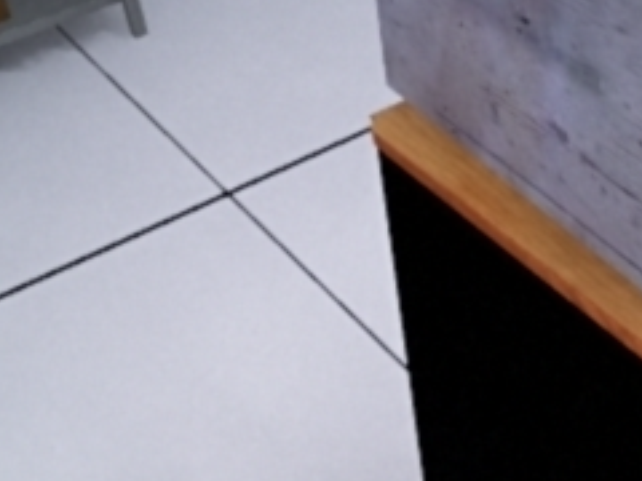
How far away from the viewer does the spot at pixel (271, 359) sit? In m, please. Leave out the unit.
1.84
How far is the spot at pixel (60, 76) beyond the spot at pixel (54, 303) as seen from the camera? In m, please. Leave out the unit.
0.58
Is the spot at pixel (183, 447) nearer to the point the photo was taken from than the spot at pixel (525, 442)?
No.
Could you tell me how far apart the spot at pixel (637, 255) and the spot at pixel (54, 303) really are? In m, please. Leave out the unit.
1.43
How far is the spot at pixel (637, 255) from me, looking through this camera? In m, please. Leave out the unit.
0.74
